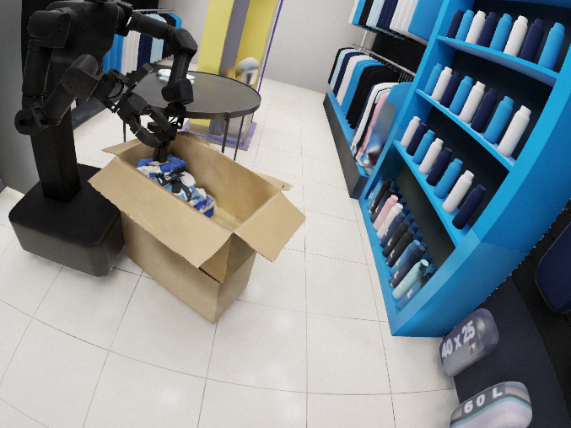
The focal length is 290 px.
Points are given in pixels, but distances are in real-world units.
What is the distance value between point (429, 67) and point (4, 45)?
2.622 m

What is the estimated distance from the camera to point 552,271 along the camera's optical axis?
0.777 m

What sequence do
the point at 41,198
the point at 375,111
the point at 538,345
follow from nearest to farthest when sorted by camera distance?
the point at 538,345, the point at 41,198, the point at 375,111

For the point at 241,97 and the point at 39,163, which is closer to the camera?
the point at 39,163

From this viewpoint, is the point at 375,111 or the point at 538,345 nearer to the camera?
the point at 538,345

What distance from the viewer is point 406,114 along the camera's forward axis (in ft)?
6.215

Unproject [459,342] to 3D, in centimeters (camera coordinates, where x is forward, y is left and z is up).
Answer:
(118.9, -89.0, -66.3)

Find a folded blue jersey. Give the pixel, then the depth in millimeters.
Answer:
(143,167), 1071 millimeters

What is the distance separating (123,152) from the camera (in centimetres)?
104.4

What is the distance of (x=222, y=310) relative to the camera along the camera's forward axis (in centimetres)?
129.5

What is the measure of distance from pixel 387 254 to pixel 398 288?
32.4cm

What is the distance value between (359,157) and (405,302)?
1280 mm

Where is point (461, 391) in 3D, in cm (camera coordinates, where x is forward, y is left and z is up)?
(119.9, -99.9, -100.9)

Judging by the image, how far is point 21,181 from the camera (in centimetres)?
132.2

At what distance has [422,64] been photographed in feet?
5.517

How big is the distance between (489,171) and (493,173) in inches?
1.47

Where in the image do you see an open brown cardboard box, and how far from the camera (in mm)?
[252, 219], 955 mm

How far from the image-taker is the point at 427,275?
1351 mm

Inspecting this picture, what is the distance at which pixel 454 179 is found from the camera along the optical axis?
4.469 feet
